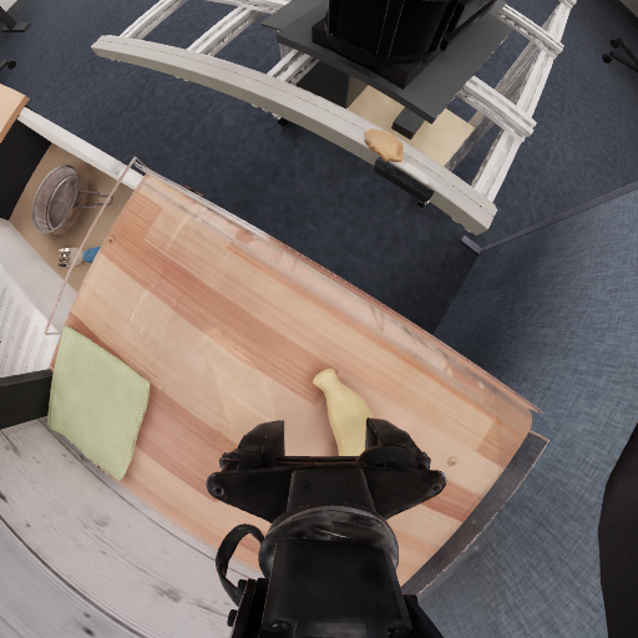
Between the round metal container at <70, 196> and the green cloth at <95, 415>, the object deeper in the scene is the round metal container.
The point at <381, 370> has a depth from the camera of 22 cm.
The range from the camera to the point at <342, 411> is 20 cm.
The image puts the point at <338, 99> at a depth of 64 cm.
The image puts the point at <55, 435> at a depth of 21 cm.
